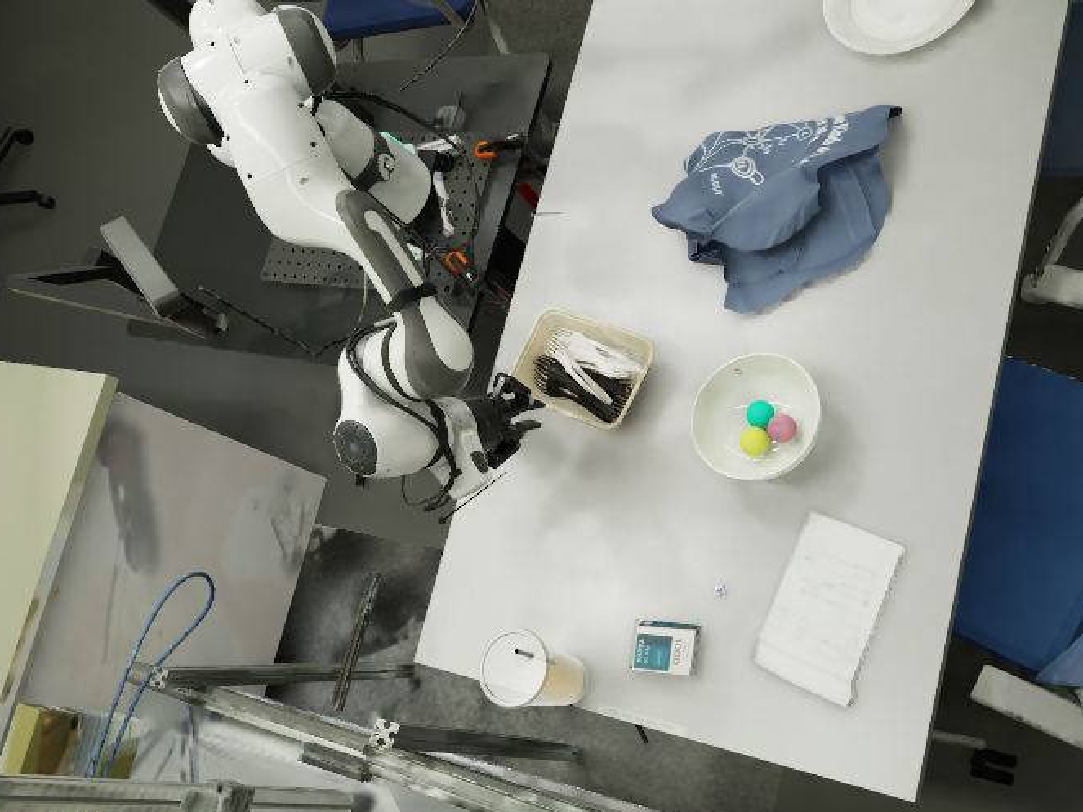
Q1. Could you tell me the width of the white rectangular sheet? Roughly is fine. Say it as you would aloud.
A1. Fourteen centimetres

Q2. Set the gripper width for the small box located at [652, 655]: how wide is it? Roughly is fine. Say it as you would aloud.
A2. Nine centimetres

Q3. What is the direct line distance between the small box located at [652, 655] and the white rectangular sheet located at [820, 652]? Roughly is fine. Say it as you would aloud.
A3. Twenty-three centimetres

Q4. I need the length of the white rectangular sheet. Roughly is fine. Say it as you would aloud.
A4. Twenty-two centimetres

